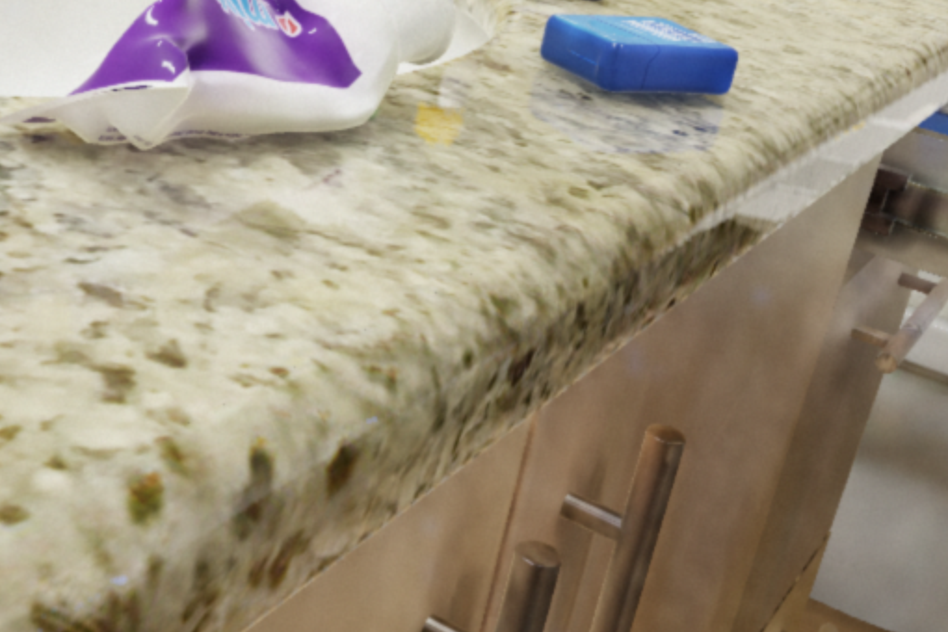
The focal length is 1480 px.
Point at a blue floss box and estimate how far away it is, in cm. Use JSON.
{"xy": [683, 62], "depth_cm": 43.5}
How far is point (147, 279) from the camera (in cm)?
25.5
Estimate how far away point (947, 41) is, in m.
0.637
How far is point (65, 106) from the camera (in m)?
0.304
